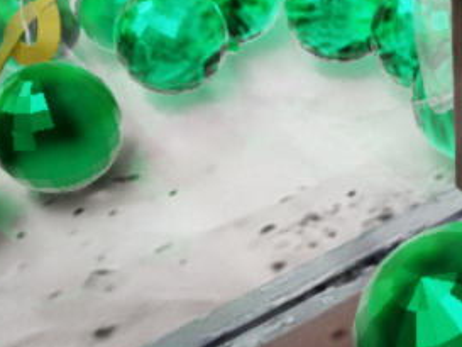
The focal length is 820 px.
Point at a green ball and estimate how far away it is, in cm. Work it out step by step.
Location: (173, 44)
Edges: (113, 37), (228, 37)
Span in the image = 228 - 113 = 115 px
Physical span ≈ 5.0 cm
Distance from the camera = focal length × physical span / span in the image = 820 × 5.0 / 115 = 35.7 cm
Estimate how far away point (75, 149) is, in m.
0.303
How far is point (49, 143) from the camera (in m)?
0.299
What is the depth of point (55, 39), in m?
0.339
